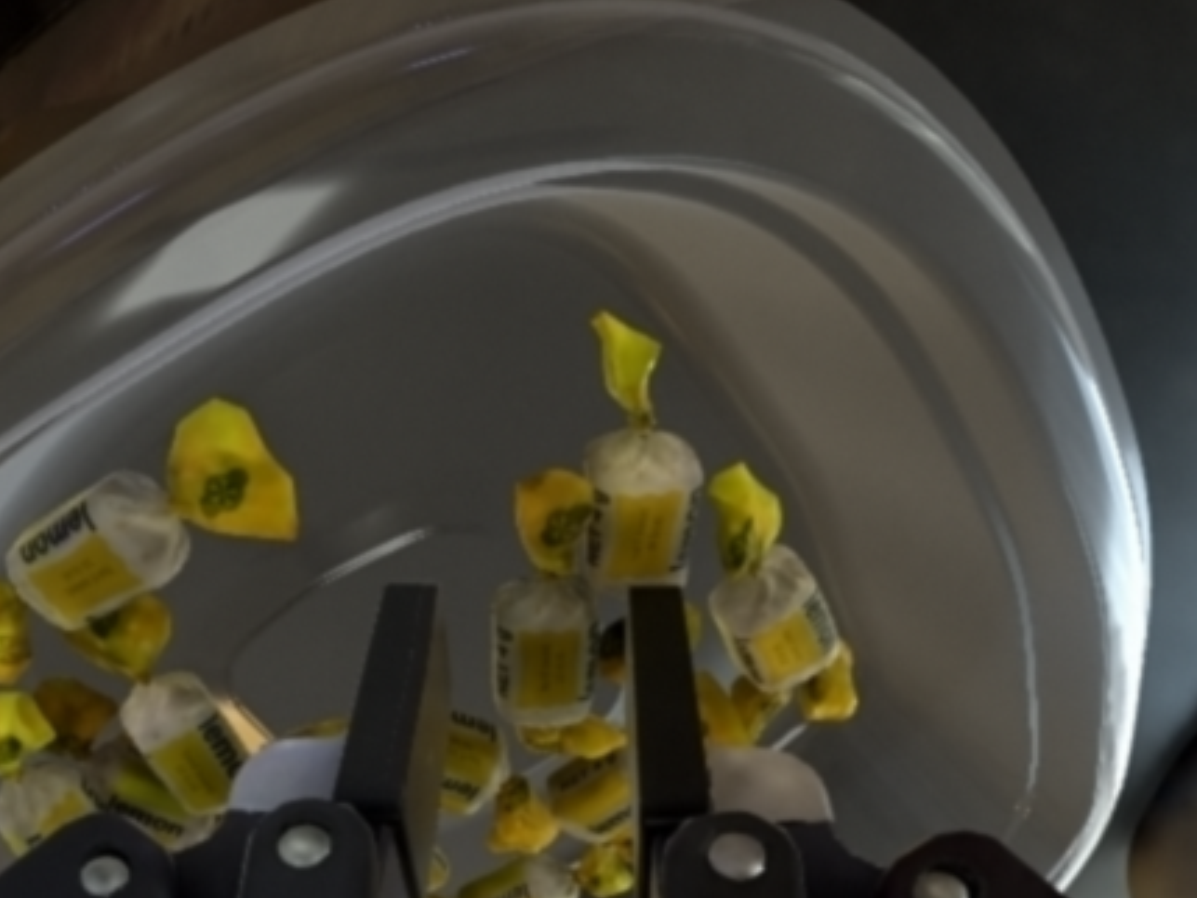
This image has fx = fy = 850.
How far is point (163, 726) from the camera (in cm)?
10.0
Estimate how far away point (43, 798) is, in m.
0.10
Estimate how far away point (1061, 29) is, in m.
0.11
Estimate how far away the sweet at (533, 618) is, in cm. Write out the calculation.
Real size ≈ 1.4 cm
Endpoints: (494, 623), (596, 610)
Apparent size = √((596 − 494)² + (623 − 610)²) = 103 px
Distance = focal length × real size / apparent size = 850 × 1.4 / 103 = 11.6 cm
